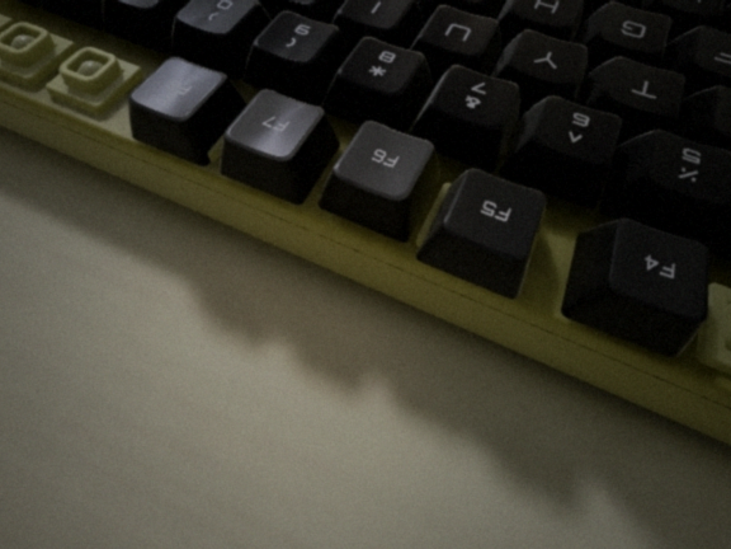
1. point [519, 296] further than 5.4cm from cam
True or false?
True.
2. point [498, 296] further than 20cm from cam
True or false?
False.
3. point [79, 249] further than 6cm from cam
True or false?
True.
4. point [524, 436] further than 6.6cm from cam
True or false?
True.
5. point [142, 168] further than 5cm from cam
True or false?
True.
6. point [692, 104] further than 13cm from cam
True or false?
False.
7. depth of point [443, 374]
Around 9cm.
